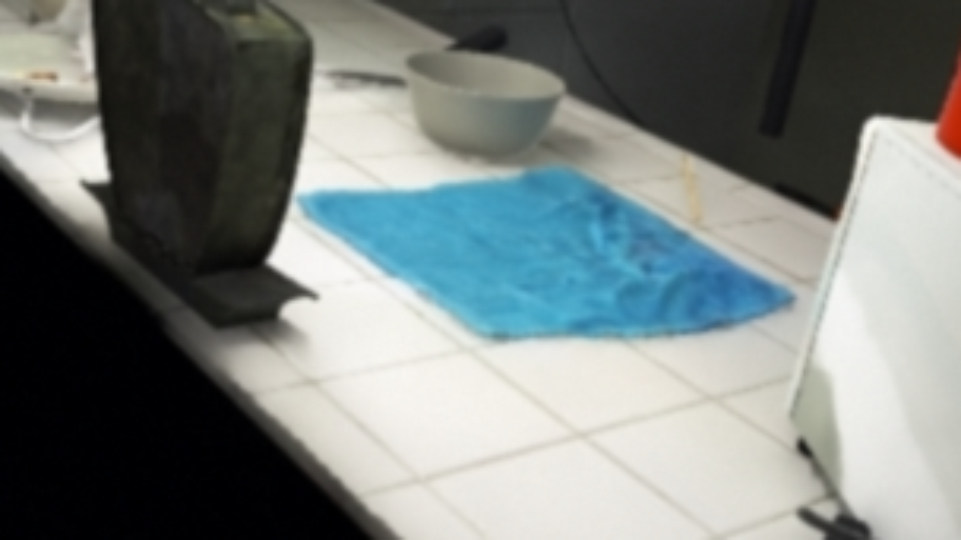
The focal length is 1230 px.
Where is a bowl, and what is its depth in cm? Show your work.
Position in the image: (453, 93)
Edges: (411, 104), (558, 104)
Apparent size = 558 - 411 = 147 px
True size ~ 13.0 cm
Depth = focal length * true size / apparent size = 1230 * 13.0 / 147 = 108.8 cm
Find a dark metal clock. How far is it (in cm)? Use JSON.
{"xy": [210, 52], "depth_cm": 66.7}
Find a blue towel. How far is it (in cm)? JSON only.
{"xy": [482, 238], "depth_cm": 92.8}
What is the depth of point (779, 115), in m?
1.87
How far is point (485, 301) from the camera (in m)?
0.83
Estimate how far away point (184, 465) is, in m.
0.77
